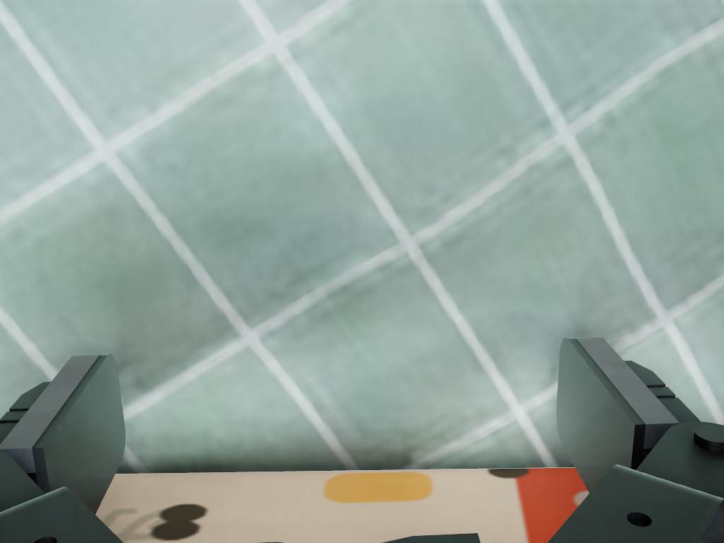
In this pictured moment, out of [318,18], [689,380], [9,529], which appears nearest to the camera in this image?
[9,529]

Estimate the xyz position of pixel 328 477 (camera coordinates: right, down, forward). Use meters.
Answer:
(-0.007, 0.045, 0.167)

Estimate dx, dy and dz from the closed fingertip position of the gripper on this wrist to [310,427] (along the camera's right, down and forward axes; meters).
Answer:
(-0.007, 0.013, 0.013)

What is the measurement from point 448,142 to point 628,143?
3.7cm

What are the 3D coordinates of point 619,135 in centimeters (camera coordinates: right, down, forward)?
(5.1, -2.7, 15.3)

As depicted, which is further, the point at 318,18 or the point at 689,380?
the point at 689,380

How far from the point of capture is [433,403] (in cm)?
16.7

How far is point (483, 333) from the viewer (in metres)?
0.163

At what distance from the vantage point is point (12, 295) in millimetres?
154

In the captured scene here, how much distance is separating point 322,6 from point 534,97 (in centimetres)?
4.5

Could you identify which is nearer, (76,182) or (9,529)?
(9,529)

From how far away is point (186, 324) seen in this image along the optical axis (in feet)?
0.519

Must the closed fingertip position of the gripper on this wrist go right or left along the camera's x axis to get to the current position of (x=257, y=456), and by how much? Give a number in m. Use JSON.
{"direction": "left", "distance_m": 0.019}

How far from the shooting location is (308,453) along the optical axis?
0.169 metres

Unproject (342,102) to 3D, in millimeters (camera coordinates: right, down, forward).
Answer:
(-4, -33, 147)

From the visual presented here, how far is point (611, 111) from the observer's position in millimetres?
151

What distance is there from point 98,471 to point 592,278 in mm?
104

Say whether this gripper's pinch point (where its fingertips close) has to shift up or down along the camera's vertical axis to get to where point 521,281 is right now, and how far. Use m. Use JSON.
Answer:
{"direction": "up", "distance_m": 0.020}

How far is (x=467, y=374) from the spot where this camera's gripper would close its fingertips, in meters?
0.030

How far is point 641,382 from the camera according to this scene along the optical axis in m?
0.124

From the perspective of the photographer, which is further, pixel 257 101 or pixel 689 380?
pixel 689 380

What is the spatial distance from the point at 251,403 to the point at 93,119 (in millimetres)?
66

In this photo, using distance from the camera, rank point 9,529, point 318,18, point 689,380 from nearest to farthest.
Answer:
point 9,529 → point 318,18 → point 689,380

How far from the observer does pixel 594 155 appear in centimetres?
15.4

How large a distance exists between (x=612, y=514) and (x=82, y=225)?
113mm

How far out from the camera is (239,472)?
16.8 centimetres
